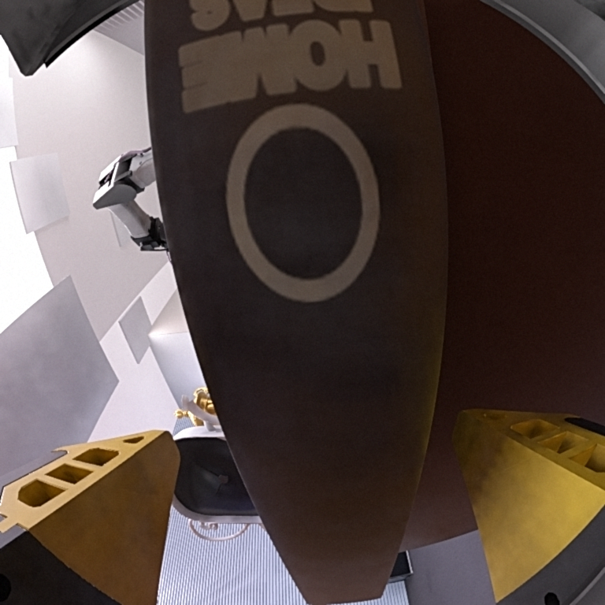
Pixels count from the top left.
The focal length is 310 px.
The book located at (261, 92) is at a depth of 3.2 centimetres.
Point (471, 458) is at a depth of 7.5 centimetres.
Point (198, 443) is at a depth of 38.9 centimetres.
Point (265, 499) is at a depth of 6.0 centimetres.
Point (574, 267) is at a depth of 10.1 centimetres.
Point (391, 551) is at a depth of 7.5 centimetres.
